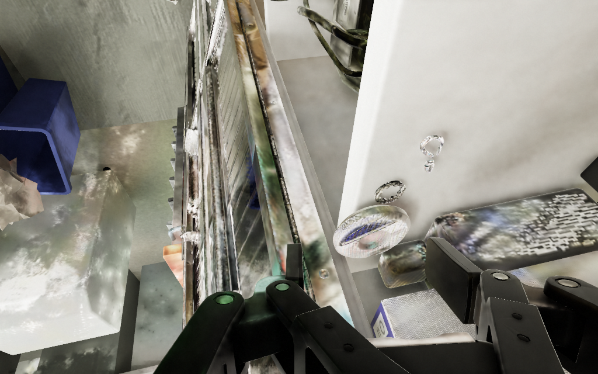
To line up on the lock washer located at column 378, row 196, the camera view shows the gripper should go up.
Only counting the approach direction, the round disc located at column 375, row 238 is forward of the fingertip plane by 2.3 centimetres.
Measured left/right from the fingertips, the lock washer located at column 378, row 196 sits 0.9 centimetres right.
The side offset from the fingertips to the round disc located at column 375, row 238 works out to 1.3 centimetres right.
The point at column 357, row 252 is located 2.5 centimetres from the end effector's fingertips.
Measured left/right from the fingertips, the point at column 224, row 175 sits 12.5 centimetres left.
